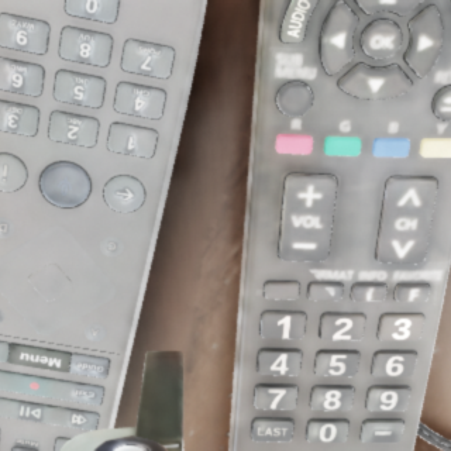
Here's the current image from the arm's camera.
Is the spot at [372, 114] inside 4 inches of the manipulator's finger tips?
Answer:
yes
